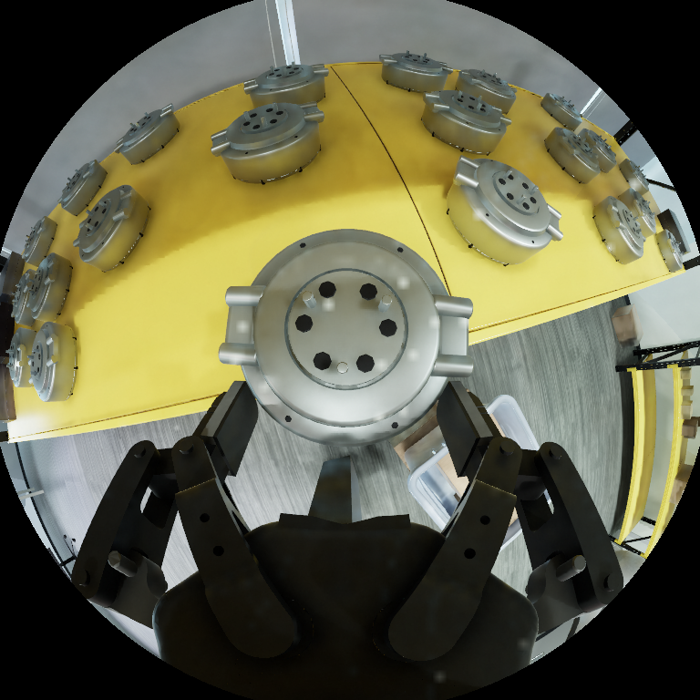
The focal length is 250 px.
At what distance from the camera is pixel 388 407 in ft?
0.29

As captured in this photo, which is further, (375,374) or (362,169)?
(362,169)

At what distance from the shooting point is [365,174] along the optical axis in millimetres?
184

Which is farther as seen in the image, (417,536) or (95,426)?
(95,426)

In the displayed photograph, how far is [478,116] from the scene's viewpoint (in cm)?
14.8

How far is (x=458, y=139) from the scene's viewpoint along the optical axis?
17.6cm

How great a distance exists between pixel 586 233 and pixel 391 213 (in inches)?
10.24

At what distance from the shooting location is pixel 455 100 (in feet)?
0.49

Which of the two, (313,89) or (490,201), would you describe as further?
(313,89)

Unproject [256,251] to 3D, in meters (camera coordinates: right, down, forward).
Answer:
(-0.073, -0.077, 0.175)

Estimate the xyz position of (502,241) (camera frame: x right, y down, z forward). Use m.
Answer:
(0.110, -0.078, 0.146)

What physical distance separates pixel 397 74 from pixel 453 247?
285 mm

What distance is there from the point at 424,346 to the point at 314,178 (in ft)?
0.61

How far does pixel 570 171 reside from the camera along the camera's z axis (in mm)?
188

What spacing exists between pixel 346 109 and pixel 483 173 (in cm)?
19.0

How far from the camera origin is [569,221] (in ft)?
0.61

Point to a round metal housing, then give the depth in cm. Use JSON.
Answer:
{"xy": [310, 313], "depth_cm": 8.9}

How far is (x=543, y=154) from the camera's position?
7.80 inches
